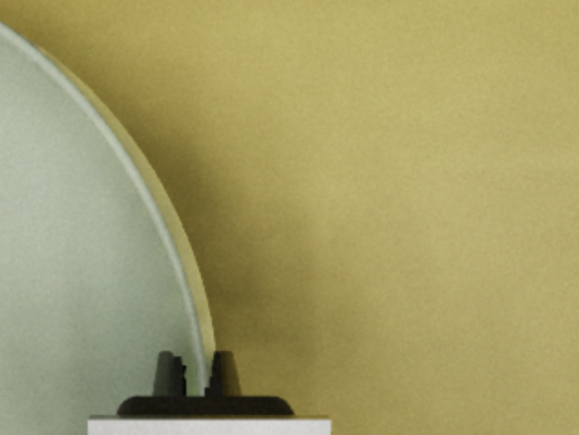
the surface at (267, 86) range from camera	0.274 metres
farthest of the surface at (236, 282) and the surface at (79, 273)	The surface at (236, 282)
depth order the surface at (366, 68) vs the surface at (112, 386) - farther	The surface at (366, 68)
the surface at (176, 74) observed depth	0.277 metres
depth reading for the surface at (419, 284)	0.274 metres
range the surface at (366, 68) to the surface at (176, 74)	0.070 metres
